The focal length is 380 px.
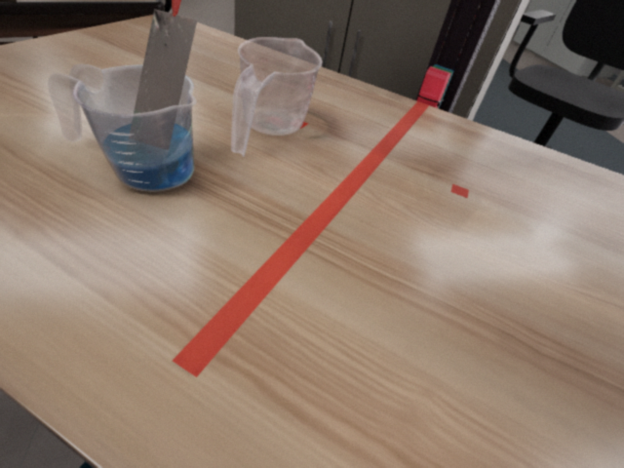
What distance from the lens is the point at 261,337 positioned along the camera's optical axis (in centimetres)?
26.3

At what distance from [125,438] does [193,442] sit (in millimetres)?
37

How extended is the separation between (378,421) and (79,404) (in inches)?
6.96

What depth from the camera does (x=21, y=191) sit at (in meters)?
0.33

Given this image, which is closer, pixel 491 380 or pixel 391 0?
pixel 491 380

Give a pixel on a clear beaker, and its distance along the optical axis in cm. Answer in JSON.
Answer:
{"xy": [145, 165], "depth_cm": 32.2}

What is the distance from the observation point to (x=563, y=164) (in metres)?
0.52

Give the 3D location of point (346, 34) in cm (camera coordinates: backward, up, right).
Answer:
(-121.1, 64.3, 11.2)

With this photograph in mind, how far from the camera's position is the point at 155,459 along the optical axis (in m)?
0.20

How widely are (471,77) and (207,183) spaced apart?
1.00m

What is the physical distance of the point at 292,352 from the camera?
0.847 feet

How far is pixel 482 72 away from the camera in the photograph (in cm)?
106.8

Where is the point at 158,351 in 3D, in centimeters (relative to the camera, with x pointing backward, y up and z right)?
(-24.5, -7.7, -10.0)

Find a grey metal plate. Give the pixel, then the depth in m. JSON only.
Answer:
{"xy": [165, 25], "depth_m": 0.332}

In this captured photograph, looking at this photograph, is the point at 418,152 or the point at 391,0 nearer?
the point at 418,152

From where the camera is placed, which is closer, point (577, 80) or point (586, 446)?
point (586, 446)

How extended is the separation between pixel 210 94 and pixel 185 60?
0.630ft

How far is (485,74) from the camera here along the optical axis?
1.07 m

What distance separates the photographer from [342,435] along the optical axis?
22.4 centimetres
